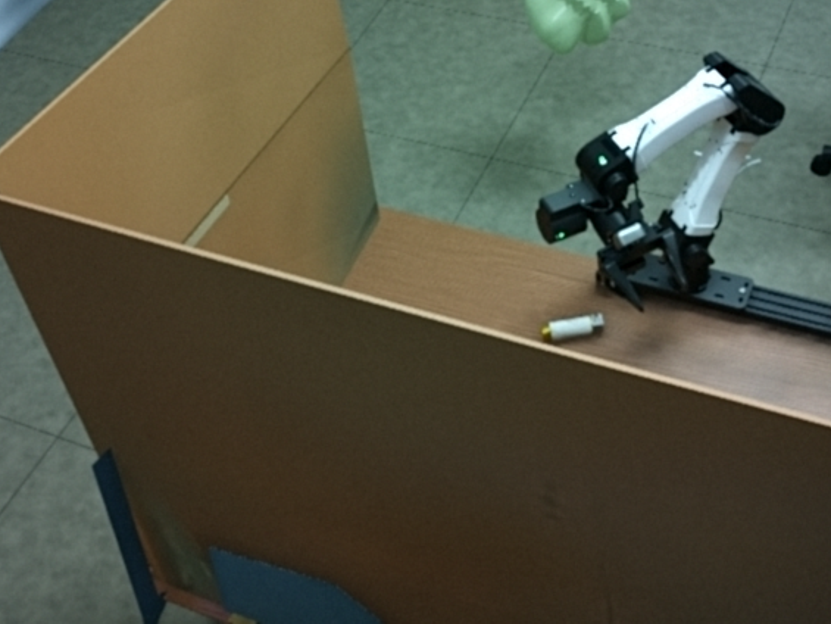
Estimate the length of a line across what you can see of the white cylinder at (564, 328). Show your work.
Physical size: about 10.2 cm
Edges: (541, 332), (602, 323)
Size in pixels = sqrt((602 - 541)^2 + (332 - 323)^2) = 62 px
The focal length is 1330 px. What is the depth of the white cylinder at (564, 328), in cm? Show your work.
Distance = focal length * physical size / size in pixels = 1330 * 10.2 / 62 = 218.8 cm
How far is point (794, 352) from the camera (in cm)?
213.1
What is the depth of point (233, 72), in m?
1.882
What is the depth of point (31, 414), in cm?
316.5
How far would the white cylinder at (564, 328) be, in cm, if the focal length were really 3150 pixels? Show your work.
Distance = focal length * physical size / size in pixels = 3150 * 10.2 / 62 = 518.2 cm
